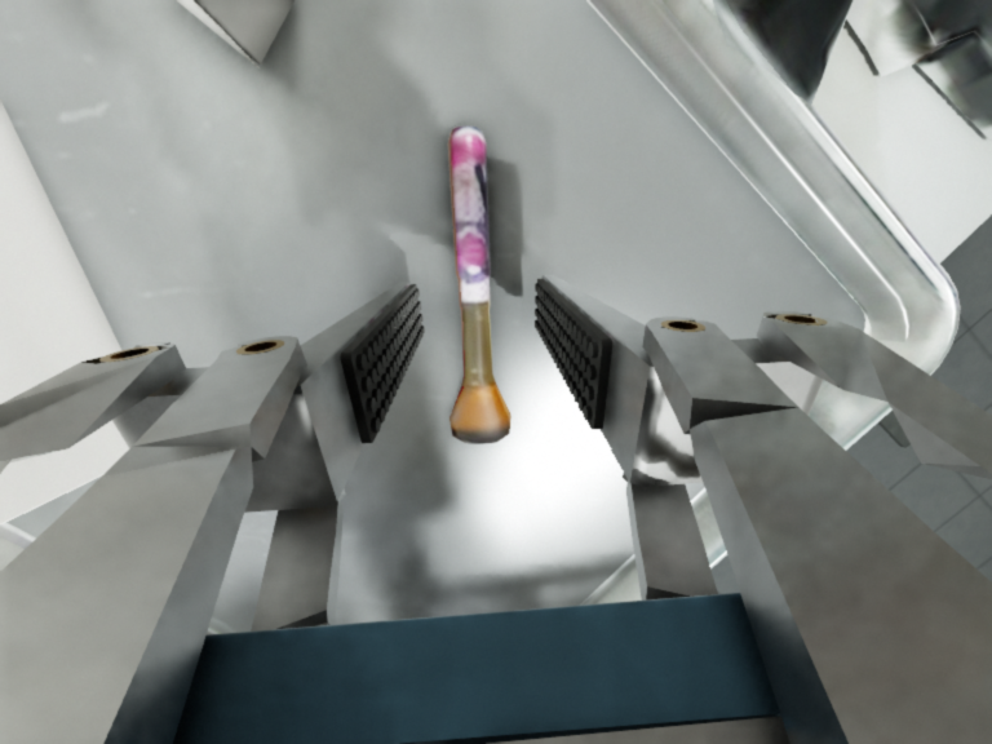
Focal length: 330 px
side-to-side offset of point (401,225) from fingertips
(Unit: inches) Roughly 1.4 inches left for point (401,225).
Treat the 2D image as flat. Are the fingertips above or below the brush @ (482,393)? In the 2D image, the fingertips are above the brush @ (482,393).
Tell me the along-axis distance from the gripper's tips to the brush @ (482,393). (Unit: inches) The brush is 0.6 inches ahead.
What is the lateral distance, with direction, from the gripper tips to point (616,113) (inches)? Probably 2.4 inches right.
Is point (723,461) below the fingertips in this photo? Yes.
